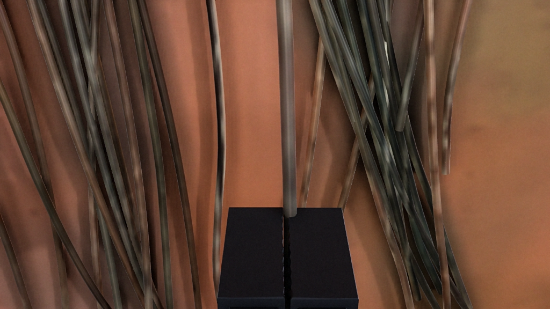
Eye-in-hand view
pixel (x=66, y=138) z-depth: 0.13 m
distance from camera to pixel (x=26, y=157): 0.13 m
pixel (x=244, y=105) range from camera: 0.13 m
